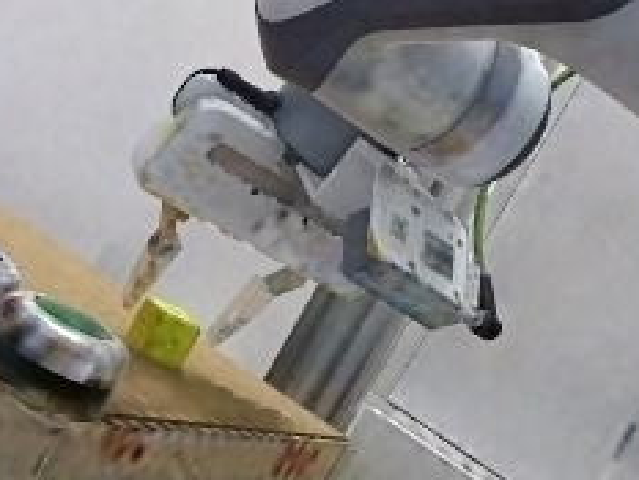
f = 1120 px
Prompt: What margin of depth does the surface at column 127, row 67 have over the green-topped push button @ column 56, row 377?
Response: about 41.3 in

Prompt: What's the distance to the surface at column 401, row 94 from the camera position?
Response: about 23.7 in

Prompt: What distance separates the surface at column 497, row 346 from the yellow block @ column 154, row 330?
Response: about 12.2 in

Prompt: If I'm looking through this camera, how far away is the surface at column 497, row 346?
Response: about 37.1 in

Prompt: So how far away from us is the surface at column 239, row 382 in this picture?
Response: about 35.1 in

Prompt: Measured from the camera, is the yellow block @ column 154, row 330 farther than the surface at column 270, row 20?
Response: yes

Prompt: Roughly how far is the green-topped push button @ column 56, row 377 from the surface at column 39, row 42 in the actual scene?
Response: about 47.2 in

